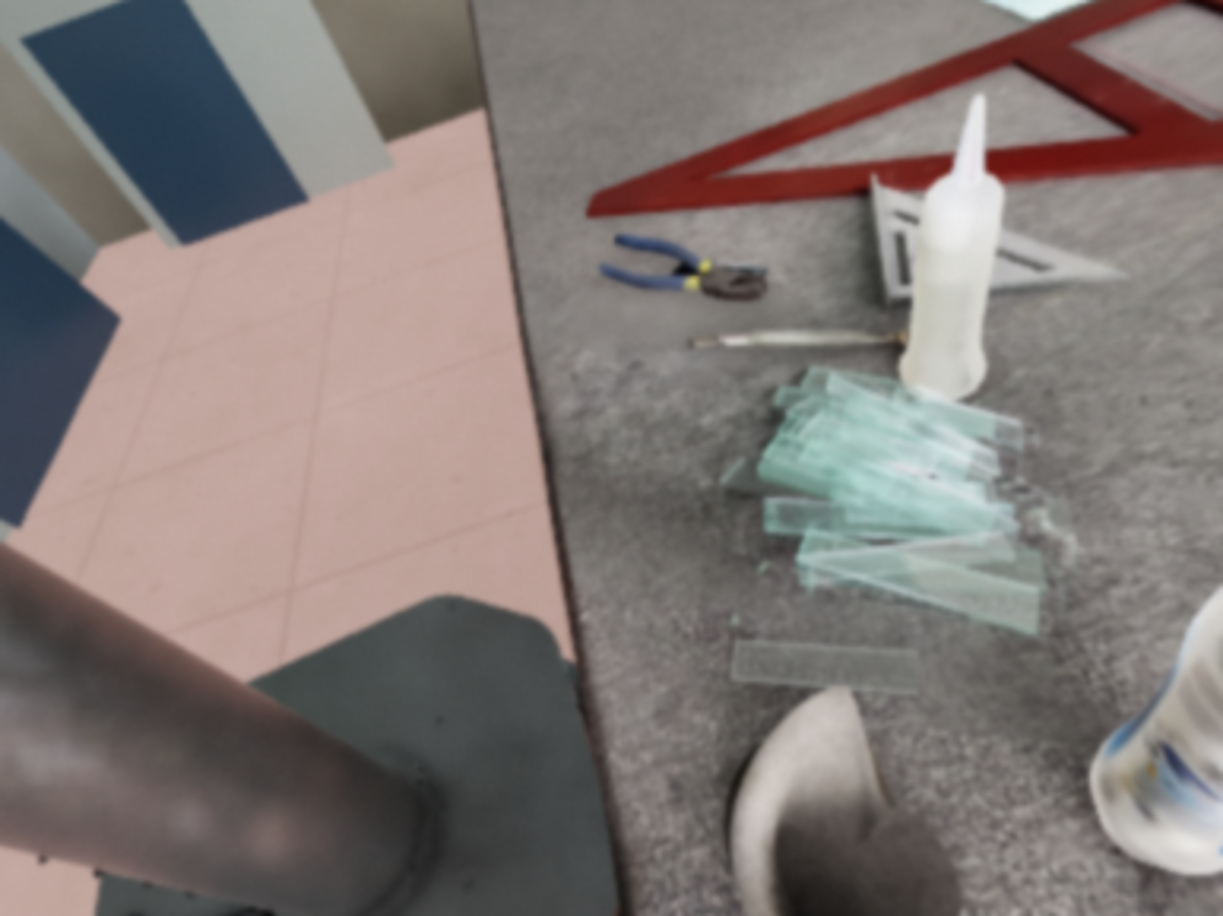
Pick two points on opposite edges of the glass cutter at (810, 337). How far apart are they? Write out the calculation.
True span ≈ 16.3 cm
Endpoints: (688, 340), (887, 336)
Span in the image = √((887 - 688)² + (340 - 336)²) = 199 px
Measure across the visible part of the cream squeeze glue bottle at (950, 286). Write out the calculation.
True span ≈ 13.9 cm
Endpoints: (939, 395), (961, 187)
Span in the image = √((961 - 939)² + (395 - 187)²) = 209 px
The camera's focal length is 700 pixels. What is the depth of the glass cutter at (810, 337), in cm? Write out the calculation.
Distance from the camera = focal length · true span / span in the image = 700 · 16.3 / 199 = 57.3 cm
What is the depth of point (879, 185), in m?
0.667
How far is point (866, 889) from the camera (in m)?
0.318
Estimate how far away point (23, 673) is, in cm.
40.4
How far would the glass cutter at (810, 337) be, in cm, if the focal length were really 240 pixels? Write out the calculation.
Distance from the camera = focal length · true span / span in the image = 240 · 16.3 / 199 = 19.7 cm
